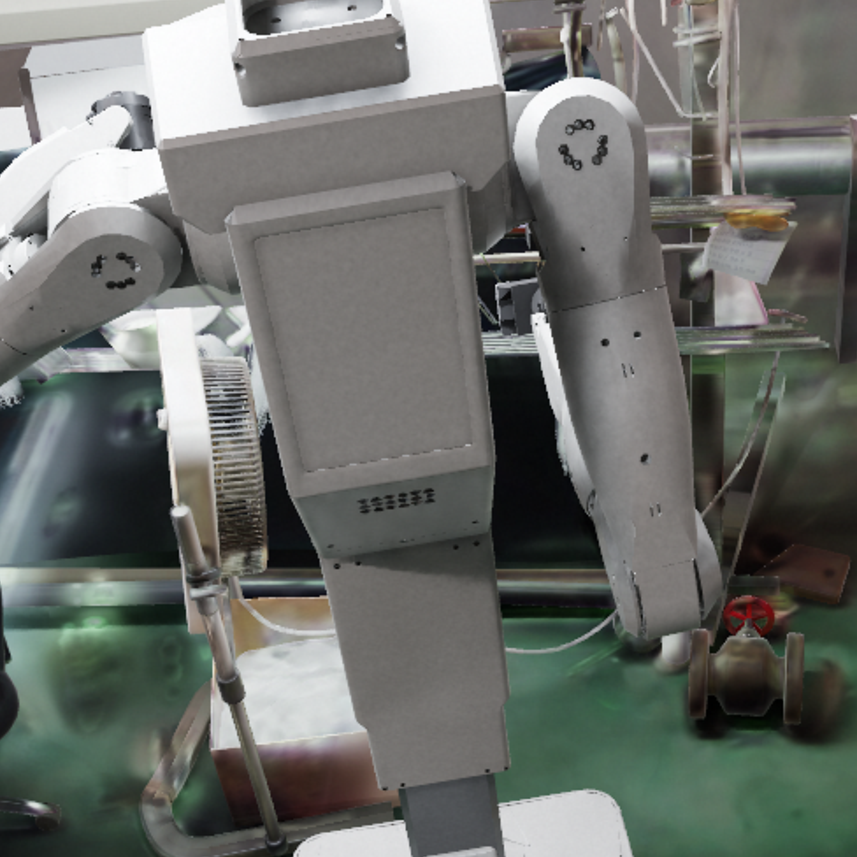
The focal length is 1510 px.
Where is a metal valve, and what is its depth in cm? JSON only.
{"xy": [745, 689], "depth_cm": 258.3}
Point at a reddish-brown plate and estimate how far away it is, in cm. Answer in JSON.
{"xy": [817, 583], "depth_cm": 287.4}
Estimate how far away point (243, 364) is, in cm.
220.4
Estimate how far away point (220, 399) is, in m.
2.137
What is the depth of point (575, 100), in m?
1.338
